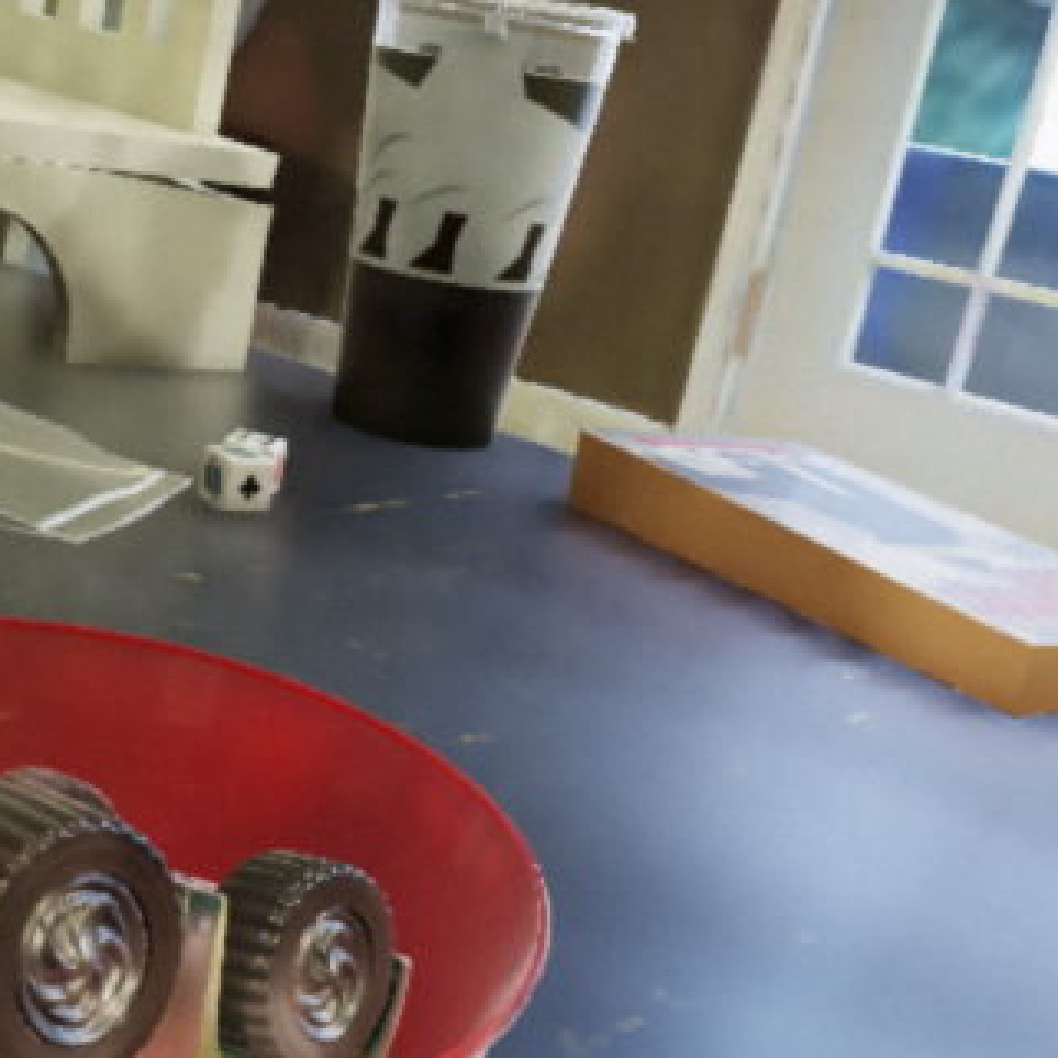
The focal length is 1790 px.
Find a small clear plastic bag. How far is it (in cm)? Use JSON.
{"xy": [74, 482], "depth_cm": 47.3}
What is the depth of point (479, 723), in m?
0.385
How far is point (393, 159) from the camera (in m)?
0.610
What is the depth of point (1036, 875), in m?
0.359
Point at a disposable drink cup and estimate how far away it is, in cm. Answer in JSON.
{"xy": [426, 255], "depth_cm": 61.1}
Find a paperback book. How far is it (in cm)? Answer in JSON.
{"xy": [960, 634], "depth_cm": 46.4}
